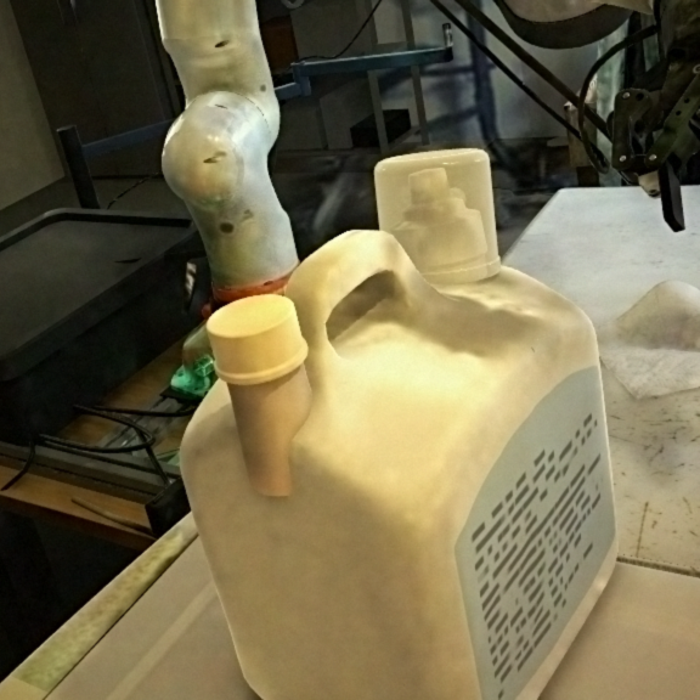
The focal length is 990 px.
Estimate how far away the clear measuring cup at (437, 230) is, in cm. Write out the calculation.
True size ≈ 7.3 cm
Opposite edges: (429, 152), (444, 285)
Size in pixels = √((444 − 429)² + (285 − 152)²) = 134 px
Depth = focal length × true size / size in pixels = 990 × 7.3 / 134 = 53.9 cm
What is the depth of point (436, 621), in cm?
44.1
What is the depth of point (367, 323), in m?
0.497
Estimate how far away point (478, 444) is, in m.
0.436
